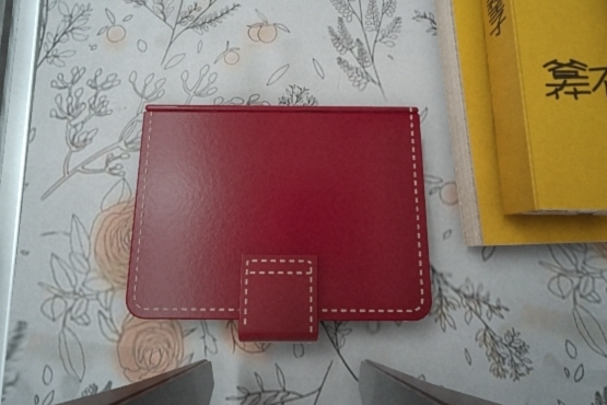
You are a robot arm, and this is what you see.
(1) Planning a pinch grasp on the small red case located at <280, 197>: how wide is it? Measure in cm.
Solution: Approx. 10.5cm.
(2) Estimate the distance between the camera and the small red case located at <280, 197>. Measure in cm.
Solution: Approx. 10.6cm.
